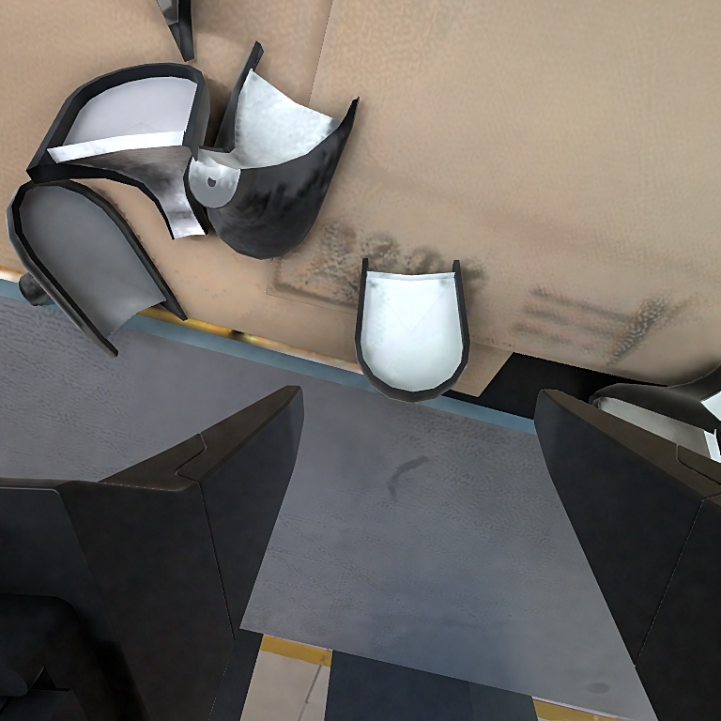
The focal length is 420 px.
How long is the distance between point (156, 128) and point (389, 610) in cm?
26.3

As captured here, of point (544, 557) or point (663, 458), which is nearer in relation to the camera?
point (663, 458)

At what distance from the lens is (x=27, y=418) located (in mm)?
203

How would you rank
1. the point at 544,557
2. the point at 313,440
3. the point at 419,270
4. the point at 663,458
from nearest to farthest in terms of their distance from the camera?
the point at 663,458, the point at 419,270, the point at 313,440, the point at 544,557

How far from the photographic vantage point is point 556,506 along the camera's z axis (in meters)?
0.206

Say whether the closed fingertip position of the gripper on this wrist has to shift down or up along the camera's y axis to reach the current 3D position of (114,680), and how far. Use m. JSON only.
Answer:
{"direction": "down", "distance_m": 0.027}

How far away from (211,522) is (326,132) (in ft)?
0.429

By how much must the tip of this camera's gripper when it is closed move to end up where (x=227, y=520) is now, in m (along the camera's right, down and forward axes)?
(-0.038, 0.015, -0.041)

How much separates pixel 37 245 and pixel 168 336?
2.19 inches

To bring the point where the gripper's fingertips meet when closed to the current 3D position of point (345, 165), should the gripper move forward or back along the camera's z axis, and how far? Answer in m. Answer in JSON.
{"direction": "forward", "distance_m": 0.043}

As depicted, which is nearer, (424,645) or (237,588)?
(237,588)

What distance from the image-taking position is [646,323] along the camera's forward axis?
0.173 m

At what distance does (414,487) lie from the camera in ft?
0.677

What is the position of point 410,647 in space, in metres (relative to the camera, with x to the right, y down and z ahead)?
(0.032, 0.181, 0.263)

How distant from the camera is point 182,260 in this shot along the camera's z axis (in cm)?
17.7

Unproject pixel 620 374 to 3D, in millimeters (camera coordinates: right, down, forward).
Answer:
(114, 6, 183)

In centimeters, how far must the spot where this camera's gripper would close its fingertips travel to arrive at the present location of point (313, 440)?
9.7

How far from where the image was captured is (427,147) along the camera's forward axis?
151mm

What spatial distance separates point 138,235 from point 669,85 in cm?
20.2

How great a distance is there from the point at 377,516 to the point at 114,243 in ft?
0.573

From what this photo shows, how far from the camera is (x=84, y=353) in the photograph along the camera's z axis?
0.185m

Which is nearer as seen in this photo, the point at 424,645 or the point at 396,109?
the point at 396,109

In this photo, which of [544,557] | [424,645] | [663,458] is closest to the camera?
[663,458]

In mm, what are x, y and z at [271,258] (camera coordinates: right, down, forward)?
(-37, -43, 175)

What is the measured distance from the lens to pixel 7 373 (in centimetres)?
19.2

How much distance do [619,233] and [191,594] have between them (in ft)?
0.582

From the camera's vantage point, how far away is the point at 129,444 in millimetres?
206
